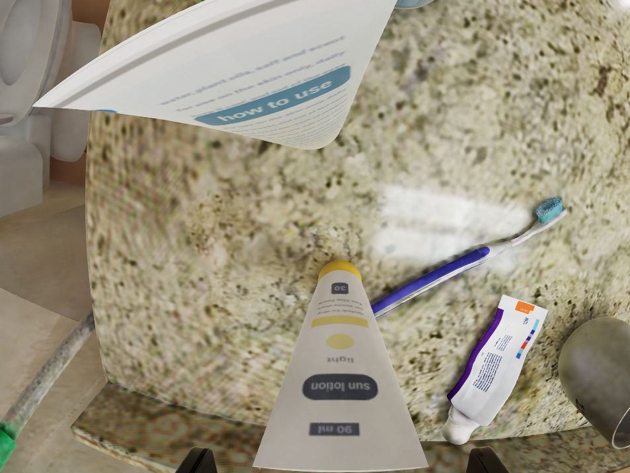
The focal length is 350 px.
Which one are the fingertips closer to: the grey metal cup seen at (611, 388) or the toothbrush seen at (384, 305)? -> The toothbrush is the closer one.
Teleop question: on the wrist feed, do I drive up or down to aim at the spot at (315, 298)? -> Go up.
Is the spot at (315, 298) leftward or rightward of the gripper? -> My answer: left.
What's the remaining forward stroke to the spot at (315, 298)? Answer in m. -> About 0.100 m, forward only.
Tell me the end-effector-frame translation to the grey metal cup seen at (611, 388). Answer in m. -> Move 0.200 m right, 0.042 m down and 0.084 m forward.
